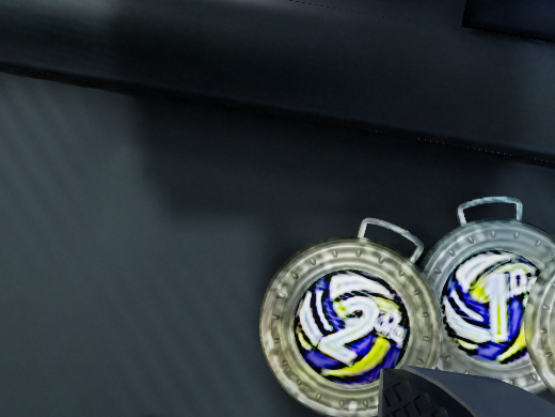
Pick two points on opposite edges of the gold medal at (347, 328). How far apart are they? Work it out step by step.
Real span ≈ 3.6 cm
Edges: (269, 367), (432, 287)
Span in the image = √((432 - 269)² + (367 - 287)²) = 182 px
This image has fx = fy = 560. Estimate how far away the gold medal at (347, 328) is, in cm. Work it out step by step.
Depth = focal length · real span / span in the image = 560 · 3.6 / 182 = 11.1 cm
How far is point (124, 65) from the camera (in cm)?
11.0
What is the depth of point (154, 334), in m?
0.115
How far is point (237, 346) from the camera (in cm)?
11.5
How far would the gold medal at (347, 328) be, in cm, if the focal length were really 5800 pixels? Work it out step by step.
Depth = focal length · real span / span in the image = 5800 · 3.6 / 182 = 114.7 cm
